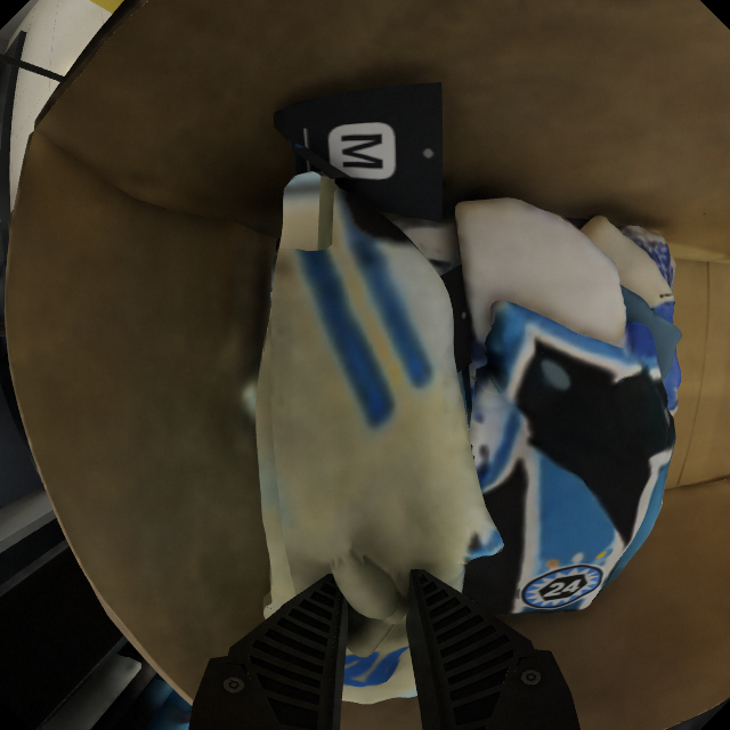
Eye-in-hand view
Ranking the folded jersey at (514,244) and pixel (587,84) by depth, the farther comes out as the folded jersey at (514,244).
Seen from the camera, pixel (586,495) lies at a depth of 6.4 inches.
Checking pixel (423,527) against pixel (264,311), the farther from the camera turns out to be pixel (264,311).
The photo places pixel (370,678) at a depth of 3.7 inches.
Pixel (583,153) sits 5.8 inches from the camera.
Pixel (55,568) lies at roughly 10.0 inches from the camera.
